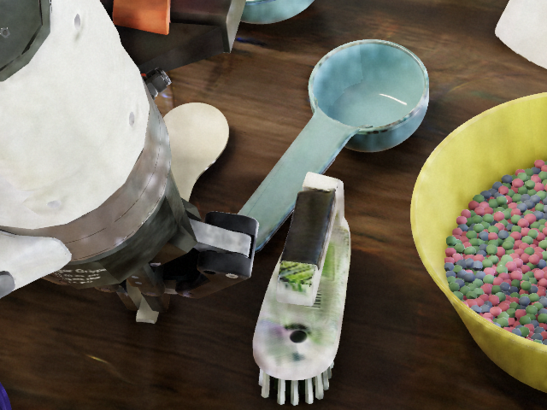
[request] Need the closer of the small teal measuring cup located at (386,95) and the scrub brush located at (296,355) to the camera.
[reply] scrub brush
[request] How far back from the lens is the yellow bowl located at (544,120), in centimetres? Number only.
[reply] 107.0
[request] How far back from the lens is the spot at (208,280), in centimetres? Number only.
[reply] 98.0
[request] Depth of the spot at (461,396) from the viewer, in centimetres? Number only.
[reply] 101.6
